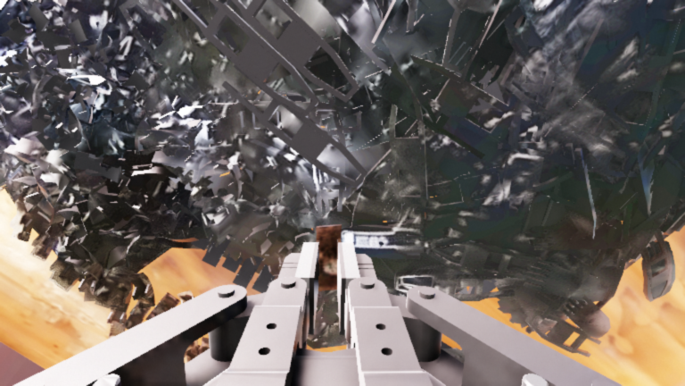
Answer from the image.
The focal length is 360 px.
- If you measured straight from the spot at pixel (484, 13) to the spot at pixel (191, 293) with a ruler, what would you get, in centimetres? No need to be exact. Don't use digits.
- Twenty-eight centimetres
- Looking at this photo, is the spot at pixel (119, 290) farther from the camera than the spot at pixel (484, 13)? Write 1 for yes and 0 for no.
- 1
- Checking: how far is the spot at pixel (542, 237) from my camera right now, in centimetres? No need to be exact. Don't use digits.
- Twenty-five centimetres
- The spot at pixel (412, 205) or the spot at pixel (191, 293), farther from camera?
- The spot at pixel (191, 293)
